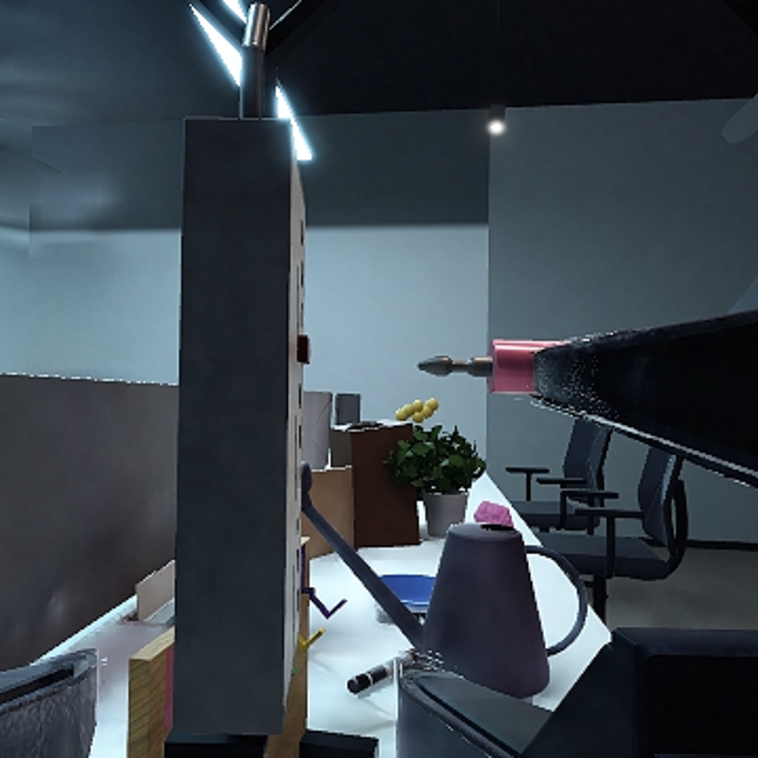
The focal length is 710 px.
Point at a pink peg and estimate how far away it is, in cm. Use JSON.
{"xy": [497, 373], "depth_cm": 15.1}
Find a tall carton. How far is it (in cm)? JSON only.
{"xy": [384, 508], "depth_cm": 153.5}
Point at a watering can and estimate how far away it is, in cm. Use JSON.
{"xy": [502, 647], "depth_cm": 76.3}
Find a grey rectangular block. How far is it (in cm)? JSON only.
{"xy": [230, 649], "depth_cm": 11.5}
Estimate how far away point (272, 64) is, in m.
0.145
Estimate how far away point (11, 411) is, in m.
0.741
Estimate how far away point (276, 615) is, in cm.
11.5
